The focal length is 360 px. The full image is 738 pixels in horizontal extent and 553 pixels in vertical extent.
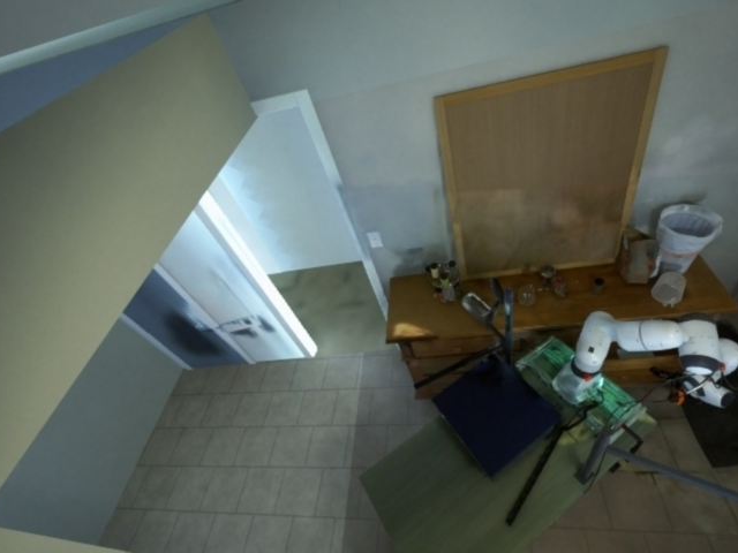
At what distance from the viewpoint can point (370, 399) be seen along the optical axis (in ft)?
9.228

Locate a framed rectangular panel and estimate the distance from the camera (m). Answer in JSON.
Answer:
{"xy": [563, 203], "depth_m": 1.783}

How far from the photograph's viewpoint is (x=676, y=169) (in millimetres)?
1671

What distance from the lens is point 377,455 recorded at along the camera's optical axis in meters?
2.510

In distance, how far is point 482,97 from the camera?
1.514 m

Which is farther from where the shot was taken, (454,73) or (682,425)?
(682,425)

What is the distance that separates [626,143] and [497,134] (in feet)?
1.901

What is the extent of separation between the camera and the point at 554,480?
57.75 inches

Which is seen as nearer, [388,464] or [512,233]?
[388,464]

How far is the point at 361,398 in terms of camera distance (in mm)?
2843

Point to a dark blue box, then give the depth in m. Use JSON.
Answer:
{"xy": [504, 433], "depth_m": 1.479}

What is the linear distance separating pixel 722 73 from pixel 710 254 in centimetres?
112.8

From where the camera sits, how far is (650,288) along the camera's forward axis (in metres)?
1.809

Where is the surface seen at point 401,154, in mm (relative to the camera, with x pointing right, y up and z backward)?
(172, 596, -1773)

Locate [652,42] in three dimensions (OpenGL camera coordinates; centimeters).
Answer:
(109.5, 90.3, -132.0)

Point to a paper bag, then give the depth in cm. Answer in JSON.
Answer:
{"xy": [645, 251], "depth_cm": 174.7}

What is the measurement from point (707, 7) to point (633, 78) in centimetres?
28.6

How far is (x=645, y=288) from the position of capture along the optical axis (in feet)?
5.967

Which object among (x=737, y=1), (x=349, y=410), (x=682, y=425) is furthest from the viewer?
(x=349, y=410)

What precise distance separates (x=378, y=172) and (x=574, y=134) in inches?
36.24
